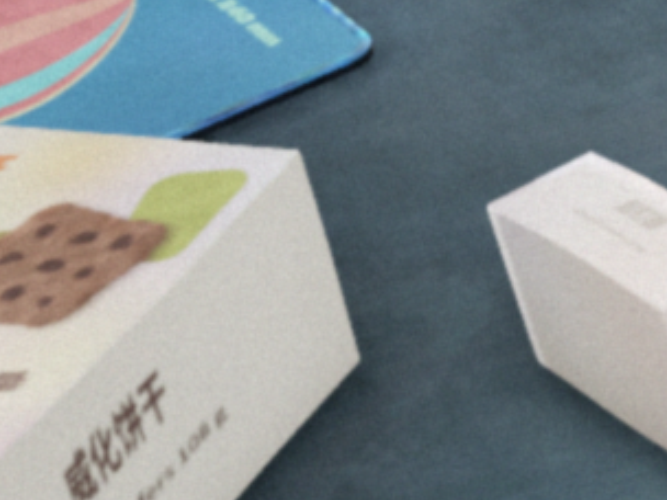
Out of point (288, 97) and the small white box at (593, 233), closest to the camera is the small white box at (593, 233).
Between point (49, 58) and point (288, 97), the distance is 7 cm.
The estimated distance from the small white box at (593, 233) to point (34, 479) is 11 cm.
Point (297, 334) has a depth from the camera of 85 cm.
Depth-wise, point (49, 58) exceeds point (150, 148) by 15 cm.
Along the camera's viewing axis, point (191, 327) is 82 cm out.
